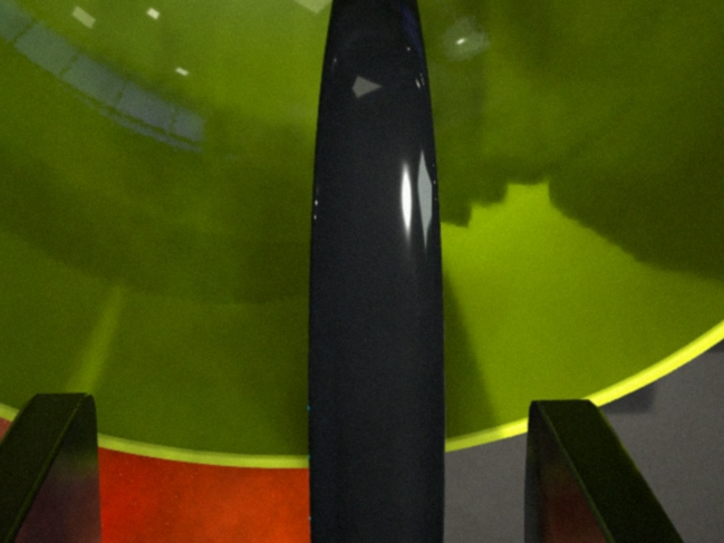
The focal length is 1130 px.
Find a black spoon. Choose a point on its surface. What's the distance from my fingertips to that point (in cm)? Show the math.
Where the fingertips would meet: at (313, 480), depth ≈ 12.1 cm
Black spoon: at (386, 474), depth ≈ 17.5 cm
Ahead = object depth − fingertip depth = 17.5 − 12.1 = 5.4 cm
Right of the fingertips ≈ 1.2 cm
Down from the fingertips ≈ 1.1 cm
Total distance = √(ahead² + right² + down²) = √(5.4² + 1.2² + 1.1²) = 5.6 cm
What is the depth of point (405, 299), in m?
0.170
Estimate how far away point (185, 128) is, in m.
0.222
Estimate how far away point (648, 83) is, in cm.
20.0
